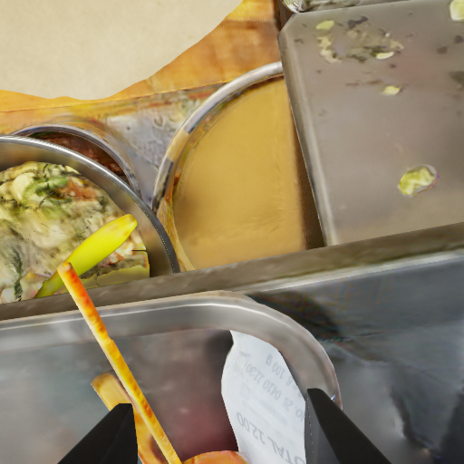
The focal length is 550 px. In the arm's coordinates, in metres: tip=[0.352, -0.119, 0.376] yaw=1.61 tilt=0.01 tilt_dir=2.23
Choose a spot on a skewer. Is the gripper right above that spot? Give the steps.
Skewer: pixel (117, 361)
Where the gripper would land: (223, 89)
Offset right in the image ≈ -0.033 m
Offset up in the image ≈ -0.023 m
Image right, in the arm's axes = (cos(yaw), sin(yaw)) = (cos(1.61), sin(1.61)) = (-0.039, 0.999)
Image up, in the arm's axes = (-sin(yaw), cos(yaw)) = (-0.999, -0.039)
Move = offset right × image right + offset up × image up = -0.033 × (-0.039, 0.999) + (-0.023) × (-0.999, -0.039) = (0.024, -0.032) m
Goal = tip + move = (0.352, -0.119) + (0.024, -0.032) = (0.376, -0.151) m
Length of the move = √(0.024² + (-0.032)²) = 0.040 m
Lined up (within 0.02 m)? 0.040 ≥ 0.02, so no
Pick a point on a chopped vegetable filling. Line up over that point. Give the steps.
Chopped vegetable filling: pixel (51, 246)
Where the gripper would land: (223, 89)
Offset right in the image ≈ -0.169 m
Offset up in the image ≈ -0.143 m
Image right, in the arm's axes = (cos(yaw), sin(yaw)) = (cos(1.61), sin(1.61)) = (-0.039, 0.999)
Image up, in the arm's axes = (-sin(yaw), cos(yaw)) = (-0.999, -0.039)
Move = offset right × image right + offset up × image up = -0.169 × (-0.039, 0.999) + (-0.143) × (-0.999, -0.039) = (0.149, -0.163) m
Goal = tip + move = (0.352, -0.119) + (0.149, -0.163) = (0.501, -0.282) m
Length of the move = √(0.149² + (-0.163)²) = 0.221 m
Lined up before moving (within 0.02 m)? 0.221 ≥ 0.02, so no
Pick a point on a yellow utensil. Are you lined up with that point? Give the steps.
Yellow utensil: pixel (81, 262)
Where the gripper would land: (223, 89)
Offset right in the image ≈ -0.137 m
Offset up in the image ≈ -0.152 m
Image right, in the arm's axes = (cos(yaw), sin(yaw)) = (cos(1.61), sin(1.61)) = (-0.039, 0.999)
Image up, in the arm's axes = (-sin(yaw), cos(yaw)) = (-0.999, -0.039)
Move = offset right × image right + offset up × image up = -0.137 × (-0.039, 0.999) + (-0.152) × (-0.999, -0.039) = (0.157, -0.131) m
Goal = tip + move = (0.352, -0.119) + (0.157, -0.131) = (0.509, -0.250) m
Length of the move = √(0.157² + (-0.131)²) = 0.204 m
Lined up (within 0.02 m)? 0.204 ≥ 0.02, so no
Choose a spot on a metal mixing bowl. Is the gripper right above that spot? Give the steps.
Metal mixing bowl: pixel (41, 151)
Where the gripper would land: (223, 89)
Offset right in the image ≈ -0.158 m
Offset up in the image ≈ -0.047 m
Image right, in the arm's axes = (cos(yaw), sin(yaw)) = (cos(1.61), sin(1.61)) = (-0.039, 0.999)
Image up, in the arm's axes = (-sin(yaw), cos(yaw)) = (-0.999, -0.039)
Move = offset right × image right + offset up × image up = -0.158 × (-0.039, 0.999) + (-0.047) × (-0.999, -0.039) = (0.053, -0.156) m
Goal = tip + move = (0.352, -0.119) + (0.053, -0.156) = (0.405, -0.275) m
Length of the move = √(0.053² + (-0.156)²) = 0.165 m
Lined up (within 0.02 m)? 0.165 ≥ 0.02, so no
